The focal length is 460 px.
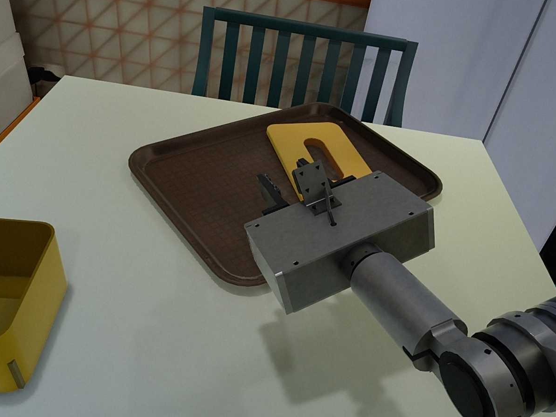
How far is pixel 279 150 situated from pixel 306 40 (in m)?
0.483

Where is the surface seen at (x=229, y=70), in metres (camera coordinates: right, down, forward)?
(-0.119, -0.337, 1.129)

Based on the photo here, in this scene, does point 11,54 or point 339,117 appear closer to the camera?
point 339,117

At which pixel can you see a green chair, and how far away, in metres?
(399, 97), 1.123 metres

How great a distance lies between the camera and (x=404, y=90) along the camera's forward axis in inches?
44.21

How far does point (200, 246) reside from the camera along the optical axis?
0.548 meters

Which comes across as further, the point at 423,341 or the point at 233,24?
the point at 233,24

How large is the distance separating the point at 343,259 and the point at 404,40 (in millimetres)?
882

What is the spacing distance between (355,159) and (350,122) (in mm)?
121

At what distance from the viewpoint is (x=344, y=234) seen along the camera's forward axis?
0.369 meters

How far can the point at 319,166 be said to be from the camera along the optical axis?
411 millimetres

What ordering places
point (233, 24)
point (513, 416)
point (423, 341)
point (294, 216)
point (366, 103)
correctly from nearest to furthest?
point (513, 416), point (423, 341), point (294, 216), point (233, 24), point (366, 103)

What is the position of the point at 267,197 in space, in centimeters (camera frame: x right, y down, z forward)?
(-1.1, -1.2, 48.1)

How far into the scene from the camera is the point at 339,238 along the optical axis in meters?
0.366

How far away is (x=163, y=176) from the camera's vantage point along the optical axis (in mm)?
665

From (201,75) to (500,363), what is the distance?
98.6 cm

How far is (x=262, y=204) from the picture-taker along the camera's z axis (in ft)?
2.130

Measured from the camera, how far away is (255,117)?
0.792m
